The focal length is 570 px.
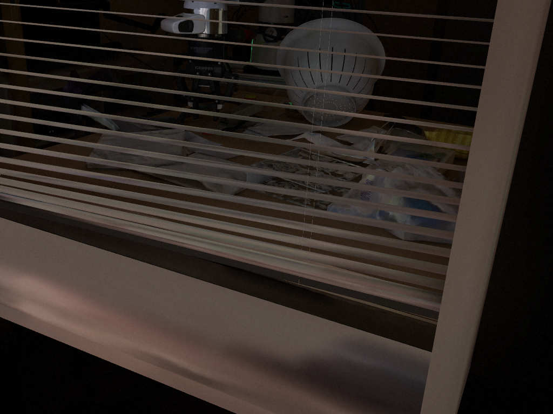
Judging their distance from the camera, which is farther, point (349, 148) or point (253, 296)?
point (349, 148)

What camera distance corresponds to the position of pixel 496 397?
0.615 metres

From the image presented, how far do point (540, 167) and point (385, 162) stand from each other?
53.2 centimetres

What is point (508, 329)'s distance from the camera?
0.581 meters

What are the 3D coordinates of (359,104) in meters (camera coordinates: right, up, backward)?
(0.194, 0.238, -1.322)

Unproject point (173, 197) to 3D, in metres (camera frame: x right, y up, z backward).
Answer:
(-0.164, 0.016, -0.898)

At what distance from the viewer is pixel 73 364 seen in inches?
56.40

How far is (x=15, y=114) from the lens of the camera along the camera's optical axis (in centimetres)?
216.3

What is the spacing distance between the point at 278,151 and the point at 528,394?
0.691 meters

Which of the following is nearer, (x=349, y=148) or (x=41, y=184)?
(x=41, y=184)

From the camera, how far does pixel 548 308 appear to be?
556 millimetres

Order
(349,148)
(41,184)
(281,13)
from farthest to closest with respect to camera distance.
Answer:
1. (281,13)
2. (349,148)
3. (41,184)

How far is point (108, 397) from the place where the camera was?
1.535 m

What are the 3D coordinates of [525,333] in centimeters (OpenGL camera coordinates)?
(25.2, -12.8, -57.5)

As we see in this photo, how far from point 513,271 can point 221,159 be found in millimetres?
621

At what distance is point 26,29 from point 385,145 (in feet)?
6.493

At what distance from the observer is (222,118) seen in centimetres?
128.5

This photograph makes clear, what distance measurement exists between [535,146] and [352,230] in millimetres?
340

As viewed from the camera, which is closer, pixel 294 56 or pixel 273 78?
pixel 294 56

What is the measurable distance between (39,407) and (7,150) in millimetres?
1556

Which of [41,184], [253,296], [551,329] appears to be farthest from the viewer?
[41,184]

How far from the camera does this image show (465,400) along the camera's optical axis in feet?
2.075

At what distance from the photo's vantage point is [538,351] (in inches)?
22.63
